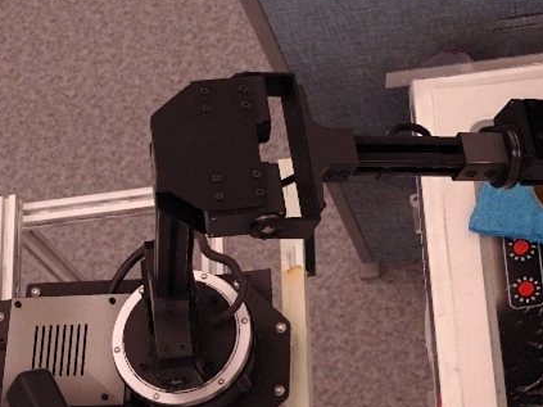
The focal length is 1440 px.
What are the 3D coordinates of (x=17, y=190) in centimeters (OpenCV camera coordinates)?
(-36.5, -1.8, 207.8)

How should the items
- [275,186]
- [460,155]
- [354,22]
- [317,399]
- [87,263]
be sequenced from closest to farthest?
[275,186]
[460,155]
[354,22]
[317,399]
[87,263]

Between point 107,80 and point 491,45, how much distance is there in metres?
0.86

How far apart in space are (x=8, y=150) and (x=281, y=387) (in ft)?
3.42

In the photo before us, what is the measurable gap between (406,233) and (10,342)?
73.4 cm

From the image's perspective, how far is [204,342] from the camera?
1123mm

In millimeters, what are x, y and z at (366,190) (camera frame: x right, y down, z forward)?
(111, -15, 1686)

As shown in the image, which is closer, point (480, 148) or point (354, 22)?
point (480, 148)

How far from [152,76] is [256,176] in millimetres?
1273

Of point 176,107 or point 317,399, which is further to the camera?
point 317,399

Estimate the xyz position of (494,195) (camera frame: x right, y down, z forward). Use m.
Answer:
(0.188, -0.006, 1.209)

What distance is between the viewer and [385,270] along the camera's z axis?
1.91 m

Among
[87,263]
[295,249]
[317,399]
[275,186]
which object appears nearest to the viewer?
[275,186]

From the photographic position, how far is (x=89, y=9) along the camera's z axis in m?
2.17

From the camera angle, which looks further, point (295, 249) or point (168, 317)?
point (295, 249)

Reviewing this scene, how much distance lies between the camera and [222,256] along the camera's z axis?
3.730 feet

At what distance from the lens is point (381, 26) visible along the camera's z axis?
4.416ft

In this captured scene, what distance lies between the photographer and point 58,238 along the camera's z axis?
2.03 m

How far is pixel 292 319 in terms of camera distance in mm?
1216

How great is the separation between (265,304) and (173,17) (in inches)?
39.71

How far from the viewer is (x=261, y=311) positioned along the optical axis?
3.942ft

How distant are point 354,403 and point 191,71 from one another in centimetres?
55.9

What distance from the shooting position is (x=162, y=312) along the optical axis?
1.05 m
